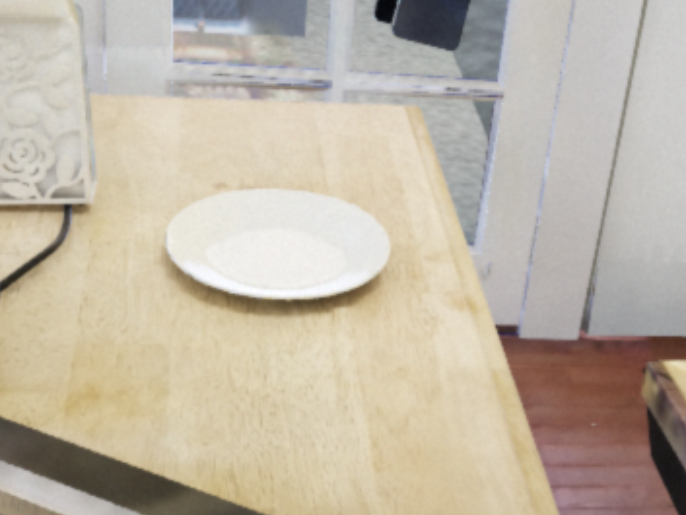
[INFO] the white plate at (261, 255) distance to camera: 40.3 inches
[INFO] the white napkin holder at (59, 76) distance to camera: 39.7 inches
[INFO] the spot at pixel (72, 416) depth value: 33.0 inches
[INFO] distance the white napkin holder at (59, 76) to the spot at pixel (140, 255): 5.8 inches
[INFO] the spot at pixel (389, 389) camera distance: 34.8 inches
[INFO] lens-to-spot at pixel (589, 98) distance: 93.8 inches
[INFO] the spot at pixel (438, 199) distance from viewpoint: 44.9 inches
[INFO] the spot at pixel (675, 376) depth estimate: 40.8 inches
